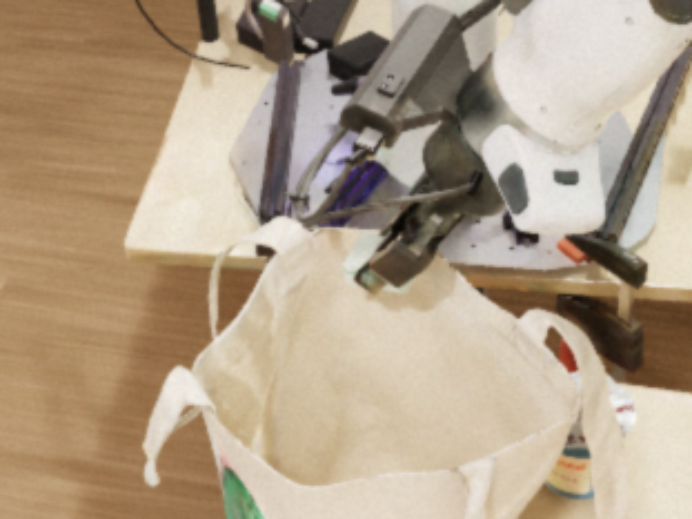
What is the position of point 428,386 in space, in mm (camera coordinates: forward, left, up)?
(1319, -70, -108)

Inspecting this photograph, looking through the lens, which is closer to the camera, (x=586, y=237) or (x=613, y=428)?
(x=613, y=428)

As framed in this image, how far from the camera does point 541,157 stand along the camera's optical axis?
0.991m

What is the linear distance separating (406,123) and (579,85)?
4.62 inches

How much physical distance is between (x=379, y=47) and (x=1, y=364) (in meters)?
1.186

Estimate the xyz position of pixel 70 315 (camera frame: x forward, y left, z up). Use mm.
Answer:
(2865, 511, -103)

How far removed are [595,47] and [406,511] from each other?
352mm

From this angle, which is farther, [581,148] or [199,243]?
[199,243]

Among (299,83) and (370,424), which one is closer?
(370,424)

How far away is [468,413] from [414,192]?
0.878 feet

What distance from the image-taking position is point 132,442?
2609mm

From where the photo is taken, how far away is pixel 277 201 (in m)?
1.690

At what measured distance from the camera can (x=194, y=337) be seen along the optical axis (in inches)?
110.15

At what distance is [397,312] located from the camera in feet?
4.196

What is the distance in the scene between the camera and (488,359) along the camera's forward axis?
1236 millimetres

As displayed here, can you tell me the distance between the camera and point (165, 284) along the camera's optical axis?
9.566 ft

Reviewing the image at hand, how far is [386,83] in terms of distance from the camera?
0.997m

